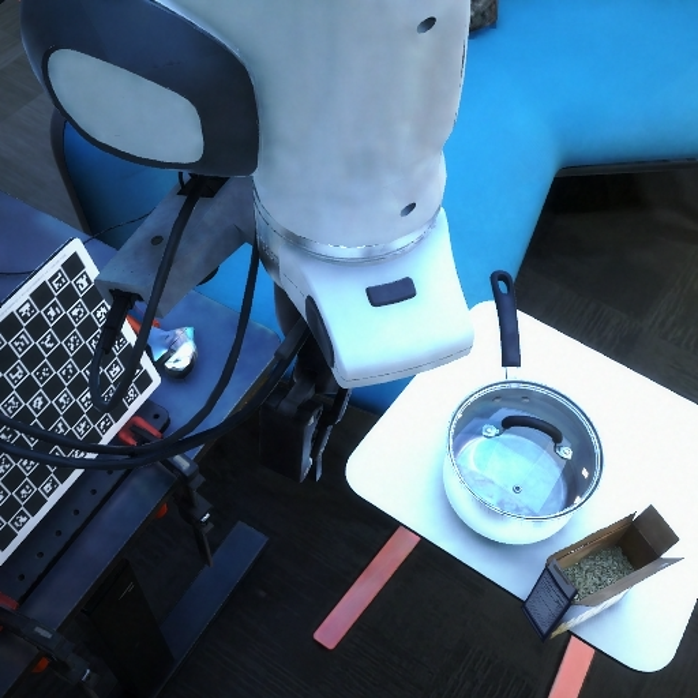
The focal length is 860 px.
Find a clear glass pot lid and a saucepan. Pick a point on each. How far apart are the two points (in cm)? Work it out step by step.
Clear glass pot lid: pixel (522, 475), depth ~ 92.2 cm
Saucepan: pixel (487, 518), depth ~ 94.3 cm
Offset across the image ~ 6.2 cm
Depth offset = 94.3 - 92.2 = 2.1 cm
Straight-line distance = sqrt(offset across the image**2 + depth offset**2) = sqrt(6.2**2 + 2.1**2) = 6.5 cm
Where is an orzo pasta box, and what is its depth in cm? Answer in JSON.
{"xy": [655, 535], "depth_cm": 85.8}
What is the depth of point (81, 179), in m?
1.194
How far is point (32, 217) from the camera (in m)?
1.067
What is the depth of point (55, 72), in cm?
33.7
